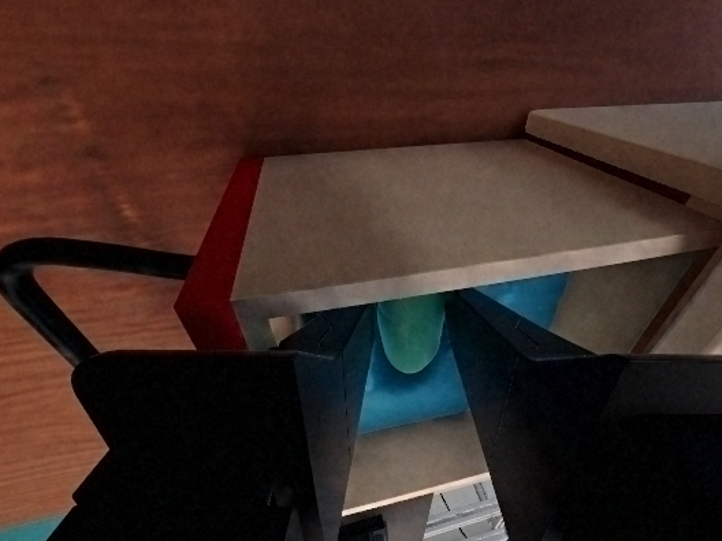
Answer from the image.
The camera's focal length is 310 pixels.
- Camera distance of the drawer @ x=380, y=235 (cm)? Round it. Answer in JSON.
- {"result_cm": 7}
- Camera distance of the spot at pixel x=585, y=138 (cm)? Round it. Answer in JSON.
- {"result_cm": 10}
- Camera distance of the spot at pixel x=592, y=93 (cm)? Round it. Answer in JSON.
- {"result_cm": 13}
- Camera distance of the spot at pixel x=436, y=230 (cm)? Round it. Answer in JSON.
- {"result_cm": 7}
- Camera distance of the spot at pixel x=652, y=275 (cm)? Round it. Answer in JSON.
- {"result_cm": 8}
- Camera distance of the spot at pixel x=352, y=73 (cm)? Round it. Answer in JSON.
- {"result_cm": 11}
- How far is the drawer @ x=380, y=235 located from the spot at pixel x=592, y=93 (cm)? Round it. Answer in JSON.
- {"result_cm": 13}
